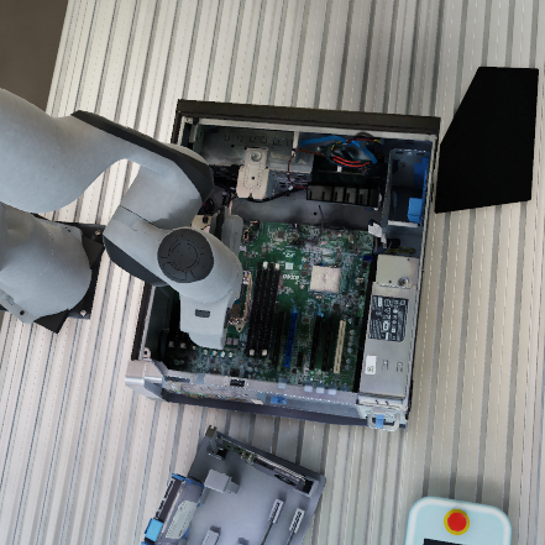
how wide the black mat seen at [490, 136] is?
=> It measures about 0.15 metres.
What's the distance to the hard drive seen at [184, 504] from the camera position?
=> The hard drive seen at [184, 504] sits about 1.37 metres away.
